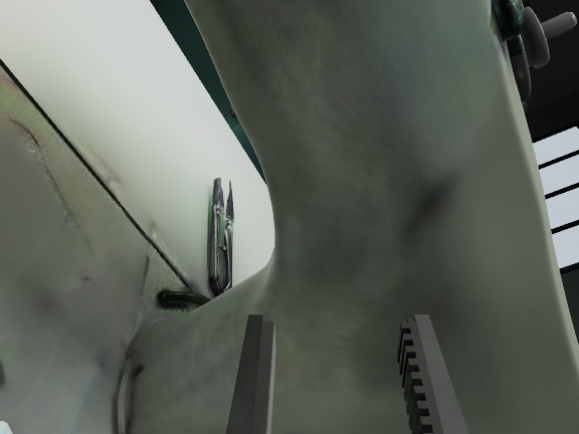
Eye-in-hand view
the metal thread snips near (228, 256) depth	0.442 metres
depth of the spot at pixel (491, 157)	0.173 metres
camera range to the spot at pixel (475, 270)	0.193 metres
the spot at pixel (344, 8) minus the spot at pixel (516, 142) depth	-0.026 metres
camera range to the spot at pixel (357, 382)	0.233 metres
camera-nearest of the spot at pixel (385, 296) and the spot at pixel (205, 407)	The spot at pixel (385, 296)
